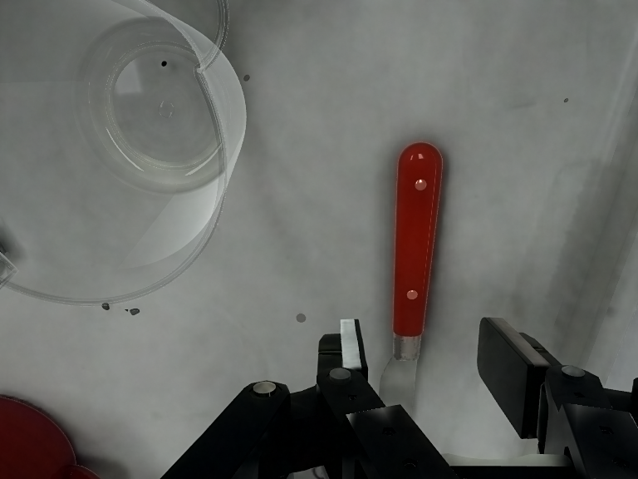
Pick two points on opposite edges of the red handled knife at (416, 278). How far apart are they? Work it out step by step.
Real size ≈ 1.5 cm
Edges: (393, 277), (429, 280)
Size in pixels = √((429 - 393)² + (280 - 277)²) = 36 px
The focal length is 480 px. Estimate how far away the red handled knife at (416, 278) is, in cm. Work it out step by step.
Depth = focal length × real size / size in pixels = 480 × 1.5 / 36 = 20.0 cm
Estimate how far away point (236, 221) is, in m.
0.208
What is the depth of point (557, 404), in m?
0.105
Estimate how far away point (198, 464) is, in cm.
8.9
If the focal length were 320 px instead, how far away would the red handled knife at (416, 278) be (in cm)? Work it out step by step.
Depth = focal length × real size / size in pixels = 320 × 1.5 / 36 = 13.3 cm
